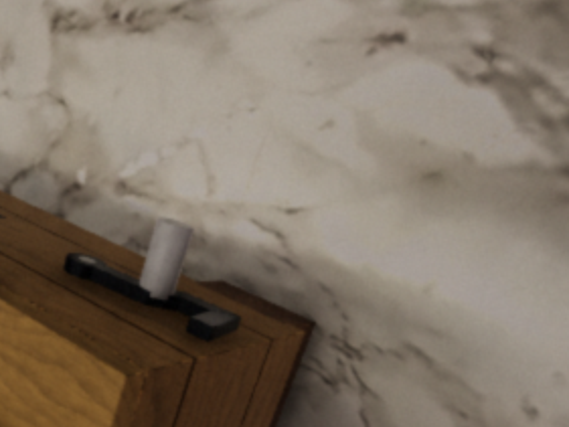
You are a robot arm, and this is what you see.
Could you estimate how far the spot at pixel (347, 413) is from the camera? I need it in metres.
Around 0.238 metres.
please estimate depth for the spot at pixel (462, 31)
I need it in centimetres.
Approximately 23.3 centimetres.
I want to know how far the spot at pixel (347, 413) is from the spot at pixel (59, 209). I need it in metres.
Best guess: 0.177 metres.
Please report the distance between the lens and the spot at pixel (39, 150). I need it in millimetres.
It's 316 millimetres away.
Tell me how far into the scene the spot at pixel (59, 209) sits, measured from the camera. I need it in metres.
That's 0.308 metres.
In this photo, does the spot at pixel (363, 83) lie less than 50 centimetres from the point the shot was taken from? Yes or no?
yes
